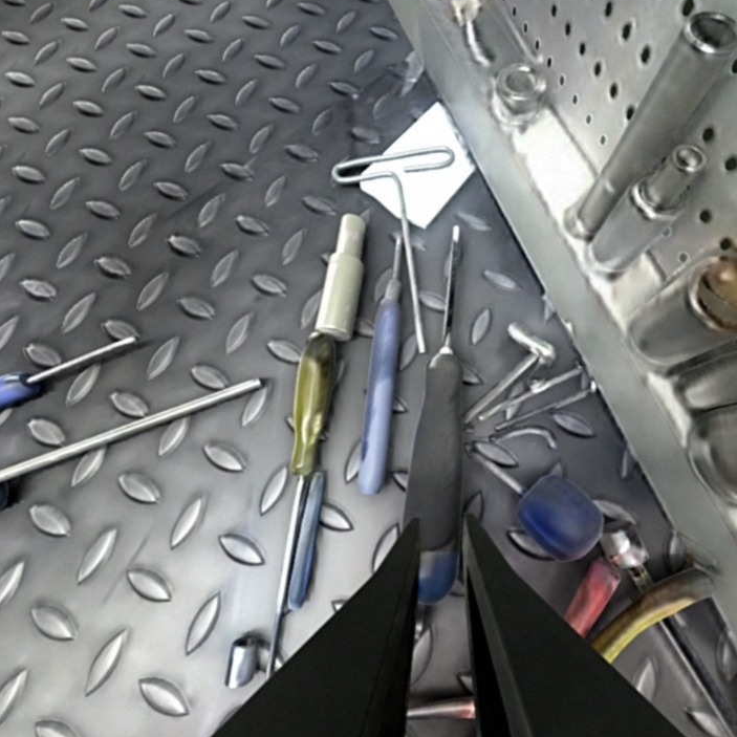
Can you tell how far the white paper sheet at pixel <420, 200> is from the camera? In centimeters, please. The white paper sheet at pixel <420, 200> sits about 21.7 cm away.
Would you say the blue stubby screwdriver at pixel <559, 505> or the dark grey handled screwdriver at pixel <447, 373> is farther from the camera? The dark grey handled screwdriver.
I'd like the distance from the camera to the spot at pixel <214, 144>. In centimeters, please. Maybe 27.6 cm.
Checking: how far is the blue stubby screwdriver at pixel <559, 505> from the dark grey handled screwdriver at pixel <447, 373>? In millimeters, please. About 79 mm apart.
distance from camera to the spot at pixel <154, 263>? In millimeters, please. It's 253 mm away.
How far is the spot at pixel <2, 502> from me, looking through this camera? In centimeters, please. I'd say 20.9 cm.
